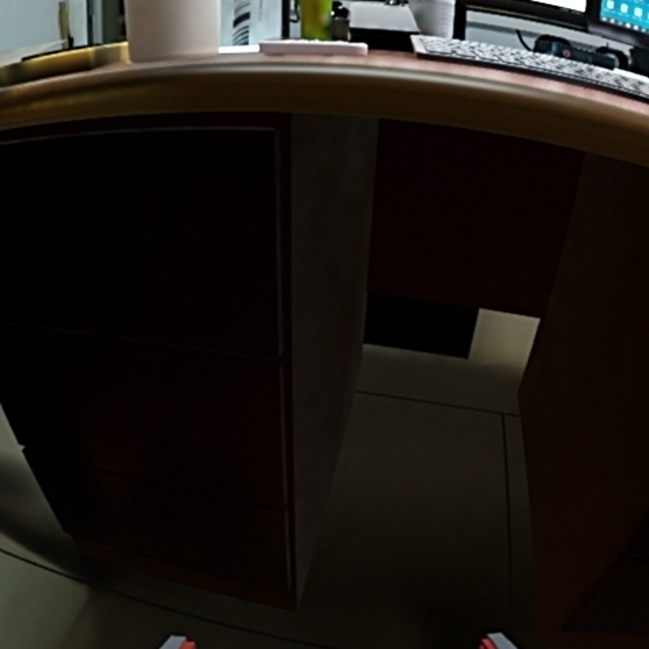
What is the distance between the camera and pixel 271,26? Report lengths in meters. About 0.516 m.
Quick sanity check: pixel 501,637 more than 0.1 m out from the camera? Yes.
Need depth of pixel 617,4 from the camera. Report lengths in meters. About 0.676 m.
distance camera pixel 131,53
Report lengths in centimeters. About 34.0 cm.
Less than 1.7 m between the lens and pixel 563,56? Yes.
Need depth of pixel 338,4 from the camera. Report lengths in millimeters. About 648 mm.
